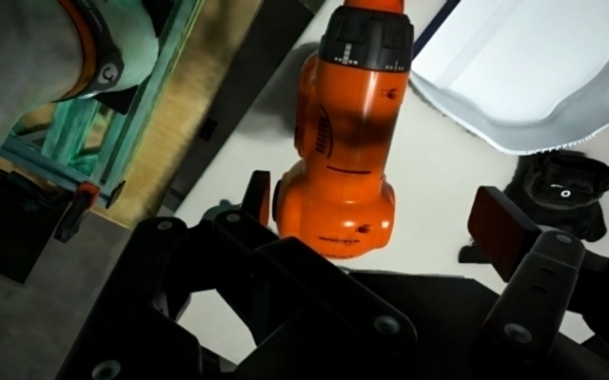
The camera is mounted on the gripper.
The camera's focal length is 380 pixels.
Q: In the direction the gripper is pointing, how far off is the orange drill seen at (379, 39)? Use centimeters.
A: 3.3 centimeters
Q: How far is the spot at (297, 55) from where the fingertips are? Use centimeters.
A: 28.8 centimeters
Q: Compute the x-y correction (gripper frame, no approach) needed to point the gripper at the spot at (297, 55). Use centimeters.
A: Left 3.9 centimeters, up 2.5 centimeters
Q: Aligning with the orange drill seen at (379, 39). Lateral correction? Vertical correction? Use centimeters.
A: Right 0.6 centimeters, up 5.9 centimeters
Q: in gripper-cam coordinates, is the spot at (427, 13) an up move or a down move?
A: Up
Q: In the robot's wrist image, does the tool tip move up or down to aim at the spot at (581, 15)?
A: Up
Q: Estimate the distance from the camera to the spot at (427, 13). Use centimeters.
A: 39.6 centimeters
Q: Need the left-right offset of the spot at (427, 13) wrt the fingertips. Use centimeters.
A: Right 9.7 centimeters
